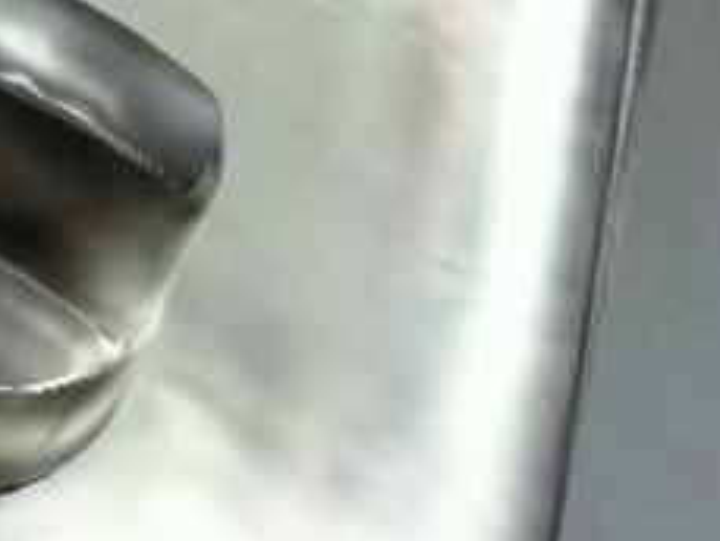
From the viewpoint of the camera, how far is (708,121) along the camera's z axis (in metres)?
1.79

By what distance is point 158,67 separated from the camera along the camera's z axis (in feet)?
1.21

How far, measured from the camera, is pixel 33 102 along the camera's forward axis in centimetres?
35.7

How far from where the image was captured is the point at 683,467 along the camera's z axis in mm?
1647

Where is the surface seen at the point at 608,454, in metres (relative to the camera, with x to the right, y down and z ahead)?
(0.099, 0.073, 1.645)

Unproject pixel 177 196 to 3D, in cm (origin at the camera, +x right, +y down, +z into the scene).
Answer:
(-1.6, -0.6, 36.2)

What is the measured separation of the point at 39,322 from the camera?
368 millimetres

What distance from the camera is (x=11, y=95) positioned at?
356mm

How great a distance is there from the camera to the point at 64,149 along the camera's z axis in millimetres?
359

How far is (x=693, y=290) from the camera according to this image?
1.72m

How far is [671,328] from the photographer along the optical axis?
1.70 metres
